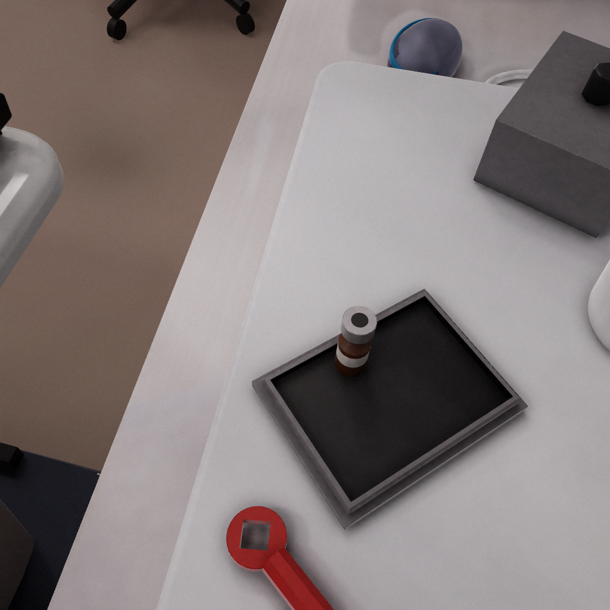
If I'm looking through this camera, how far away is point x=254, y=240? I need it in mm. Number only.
443

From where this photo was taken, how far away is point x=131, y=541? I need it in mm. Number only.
327

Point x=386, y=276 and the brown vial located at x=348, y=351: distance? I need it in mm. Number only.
80

